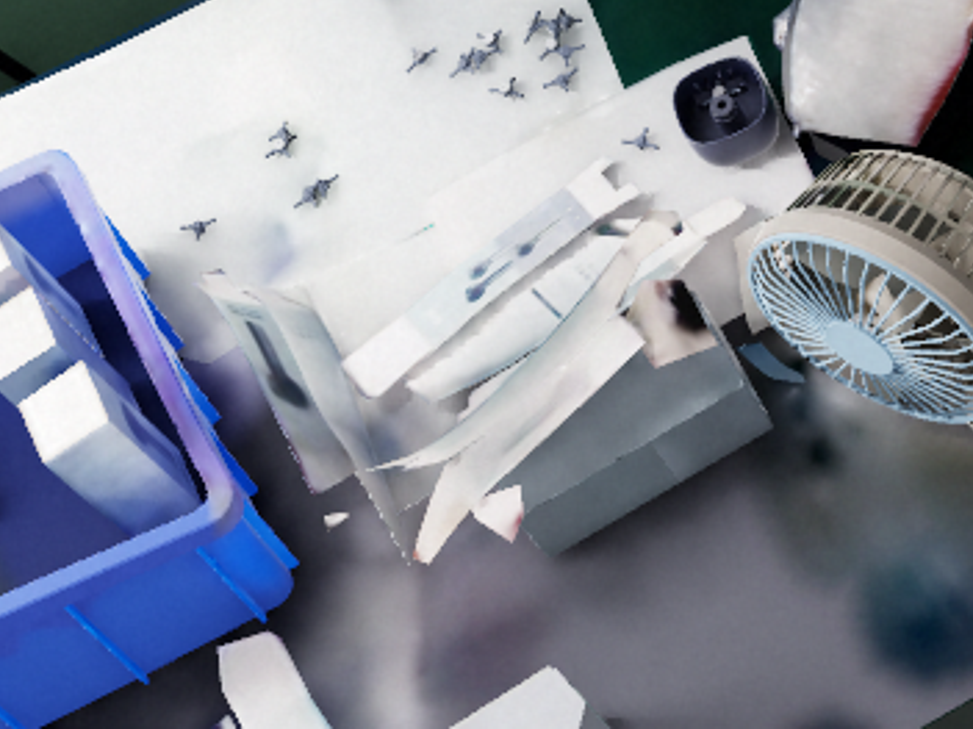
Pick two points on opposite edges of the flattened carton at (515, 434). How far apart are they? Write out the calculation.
Real size ≈ 29.7 cm
Endpoints: (424, 519), (681, 280)
Size in the image = √((681 - 424)² + (519 - 280)²) = 351 px
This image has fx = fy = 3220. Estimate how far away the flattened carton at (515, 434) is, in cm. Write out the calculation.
Depth = focal length · real size / size in the image = 3220 · 29.7 / 351 = 272.5 cm
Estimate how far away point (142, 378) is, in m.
2.987
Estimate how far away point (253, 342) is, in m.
2.896
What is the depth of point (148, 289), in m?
3.103
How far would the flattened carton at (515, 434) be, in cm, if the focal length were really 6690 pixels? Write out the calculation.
Depth = focal length · real size / size in the image = 6690 · 29.7 / 351 = 566.1 cm
